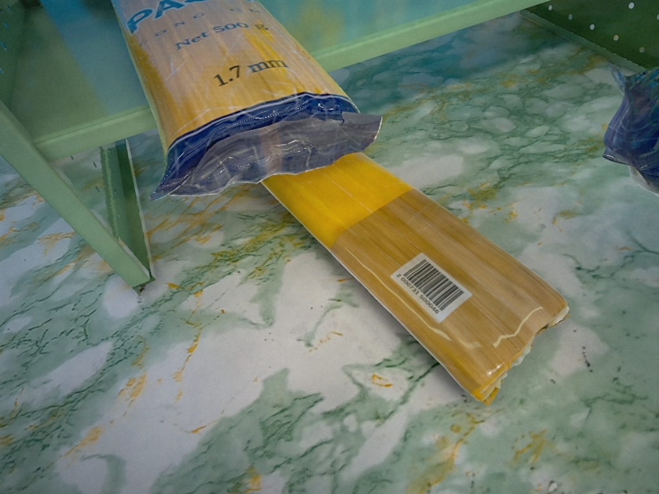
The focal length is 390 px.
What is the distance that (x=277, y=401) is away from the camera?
22.0cm

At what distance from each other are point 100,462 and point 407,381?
0.567 ft

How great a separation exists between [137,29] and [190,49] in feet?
0.152

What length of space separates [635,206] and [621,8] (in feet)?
0.776

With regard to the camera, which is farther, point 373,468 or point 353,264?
point 353,264

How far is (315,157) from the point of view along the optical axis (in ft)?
0.446

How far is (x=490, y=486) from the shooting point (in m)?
0.187

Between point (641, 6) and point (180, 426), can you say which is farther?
point (641, 6)

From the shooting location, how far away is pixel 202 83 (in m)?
0.133

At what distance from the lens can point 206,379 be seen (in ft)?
0.758

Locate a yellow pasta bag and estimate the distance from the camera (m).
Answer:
(353, 210), 0.255 m

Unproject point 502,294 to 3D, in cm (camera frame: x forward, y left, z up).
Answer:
(21.1, -9.4, -2.6)

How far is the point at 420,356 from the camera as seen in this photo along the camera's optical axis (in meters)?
0.228

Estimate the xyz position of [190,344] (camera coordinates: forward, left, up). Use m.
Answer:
(0.246, 0.088, -0.062)

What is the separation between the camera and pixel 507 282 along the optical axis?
21.5cm

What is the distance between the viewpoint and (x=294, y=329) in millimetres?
246

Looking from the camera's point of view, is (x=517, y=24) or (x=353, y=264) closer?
(x=353, y=264)

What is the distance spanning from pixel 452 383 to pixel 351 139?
15.4 cm
